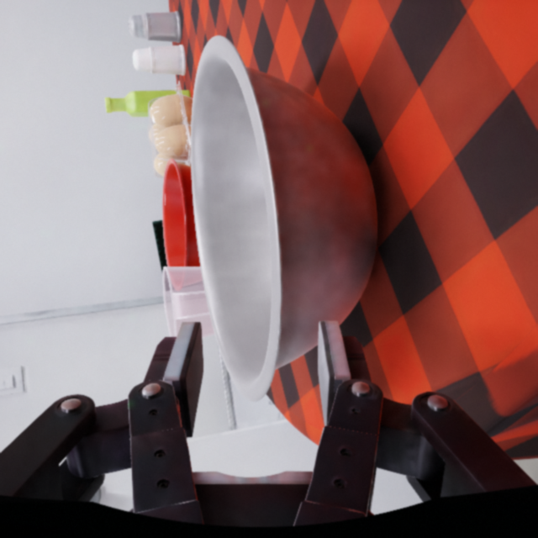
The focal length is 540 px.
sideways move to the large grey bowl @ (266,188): right by 0.1 in
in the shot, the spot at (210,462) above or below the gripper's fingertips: below
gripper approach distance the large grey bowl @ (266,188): 1.8 in
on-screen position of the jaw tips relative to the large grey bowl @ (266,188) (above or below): below
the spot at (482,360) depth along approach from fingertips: 0.8 in
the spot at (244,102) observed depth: 13.4 in
